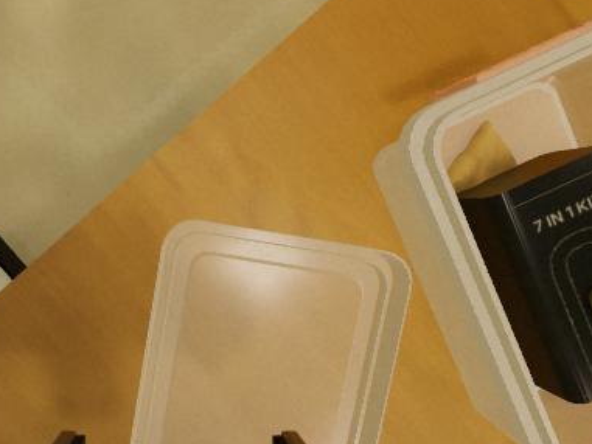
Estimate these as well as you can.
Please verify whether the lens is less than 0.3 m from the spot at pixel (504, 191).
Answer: Yes
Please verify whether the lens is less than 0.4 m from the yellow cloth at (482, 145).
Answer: Yes
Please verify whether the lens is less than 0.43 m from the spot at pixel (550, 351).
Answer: Yes
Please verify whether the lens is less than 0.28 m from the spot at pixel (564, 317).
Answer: Yes
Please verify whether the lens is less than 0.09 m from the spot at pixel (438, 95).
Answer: No
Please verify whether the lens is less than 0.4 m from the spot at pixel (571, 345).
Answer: Yes
